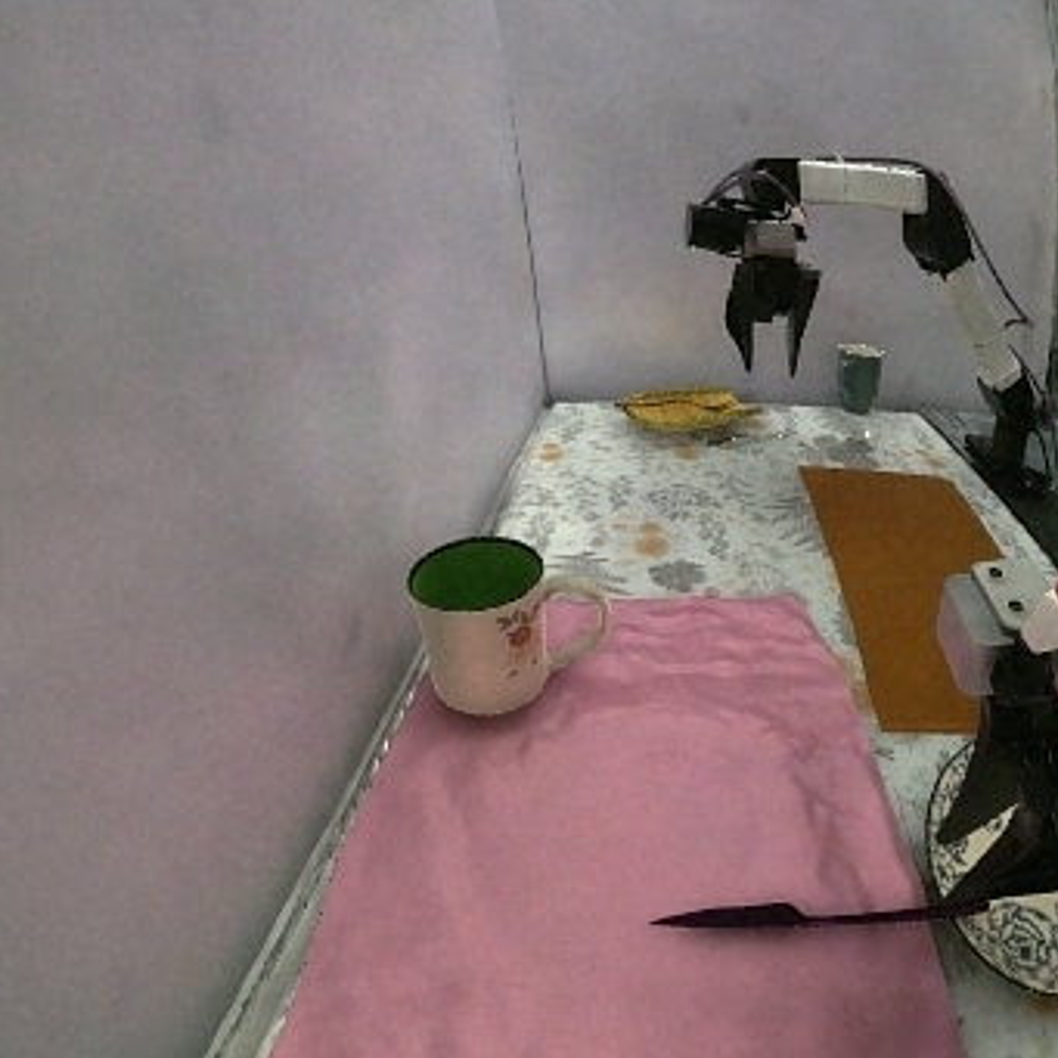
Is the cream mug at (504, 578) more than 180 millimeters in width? No.
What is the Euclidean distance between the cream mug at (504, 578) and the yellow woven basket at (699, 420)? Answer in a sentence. distance from the cream mug at (504, 578) to the yellow woven basket at (699, 420) is roughly 522 millimeters
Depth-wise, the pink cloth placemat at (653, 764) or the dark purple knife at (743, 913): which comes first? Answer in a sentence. Comparing the pink cloth placemat at (653, 764) and the dark purple knife at (743, 913), the smaller distance from the camera belongs to the dark purple knife.
